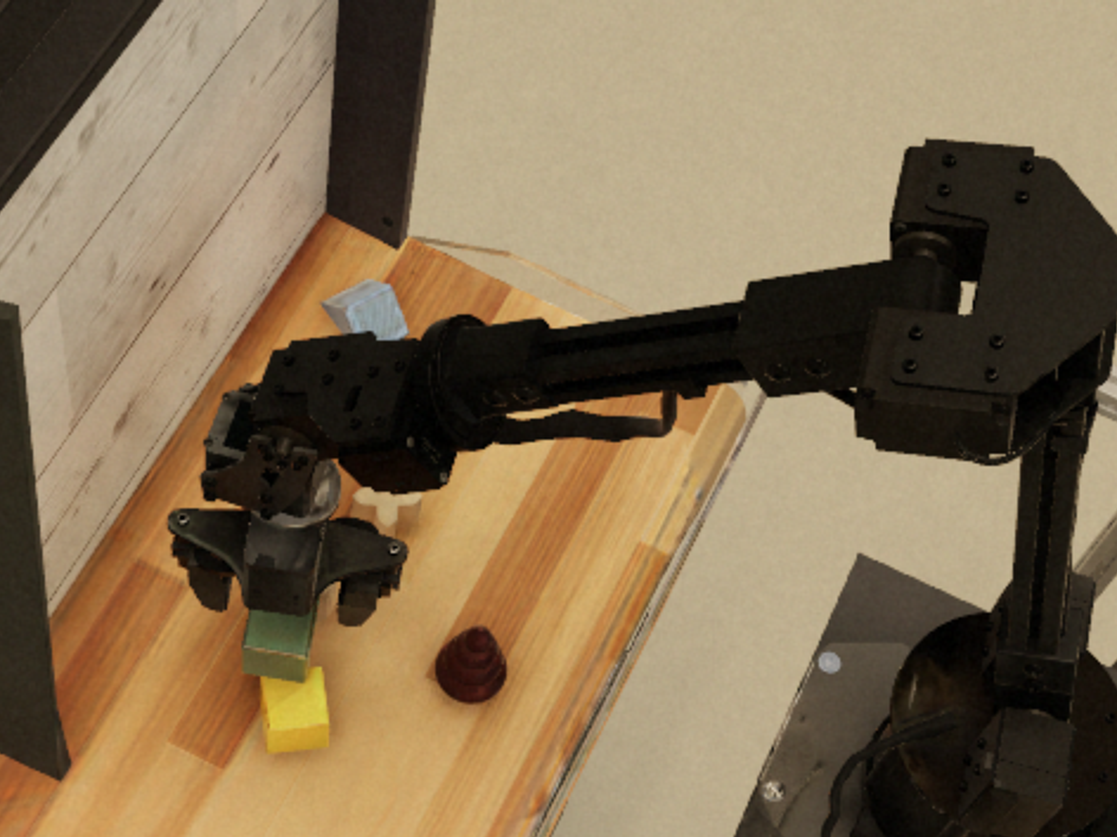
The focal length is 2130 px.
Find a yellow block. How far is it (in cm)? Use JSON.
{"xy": [304, 708], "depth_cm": 96.1}
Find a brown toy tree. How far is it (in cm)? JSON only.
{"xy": [479, 660], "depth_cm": 97.6}
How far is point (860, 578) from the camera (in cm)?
103.7
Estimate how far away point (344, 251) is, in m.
1.109
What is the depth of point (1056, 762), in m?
0.851
